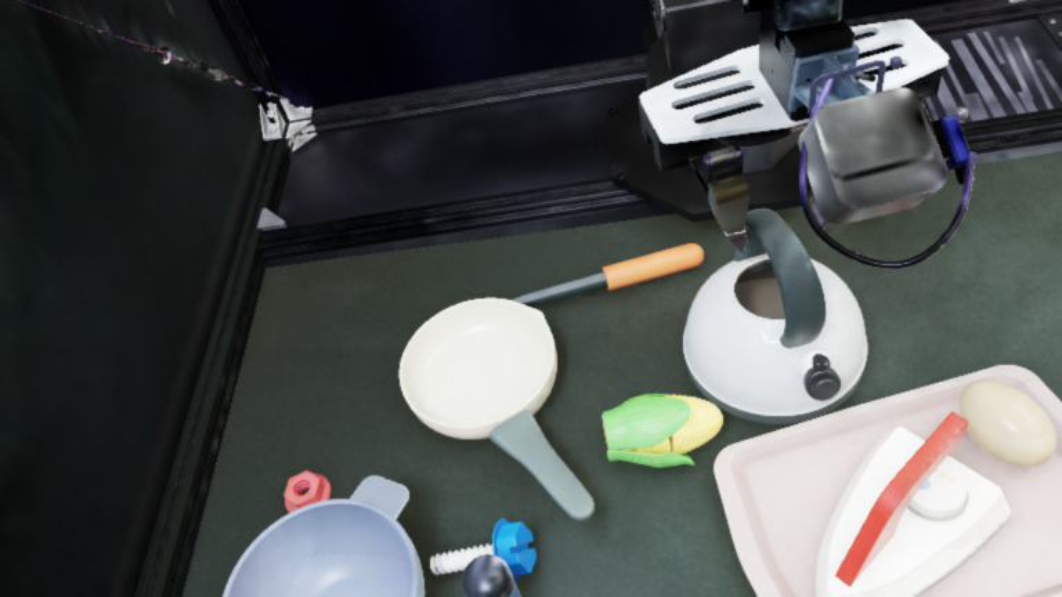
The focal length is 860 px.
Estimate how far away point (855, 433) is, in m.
0.56
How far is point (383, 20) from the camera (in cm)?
83.2
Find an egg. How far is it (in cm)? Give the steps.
Pixel: (1032, 438)
Opposite edges: (983, 447), (1031, 399)
Size in the image = sqrt((1031 - 983)^2 + (447 - 399)^2) = 68 px
Actual size: about 4.0 cm
Depth = focal length * actual size / size in the image = 860 * 4.0 / 68 = 50.6 cm
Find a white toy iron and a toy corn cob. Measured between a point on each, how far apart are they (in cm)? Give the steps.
White toy iron: at (881, 536), depth: about 46.2 cm
Toy corn cob: at (650, 418), depth: about 55.2 cm
Difference across the image: about 12.3 cm
Depth difference = 55.2 - 46.2 = 9.0 cm
Distance = sqrt(difference across the image^2 + depth difference^2) = sqrt(12.3^2 + 9.0^2) = 15.2 cm
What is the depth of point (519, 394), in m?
0.63
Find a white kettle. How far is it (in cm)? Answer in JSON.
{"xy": [758, 311], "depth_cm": 62.8}
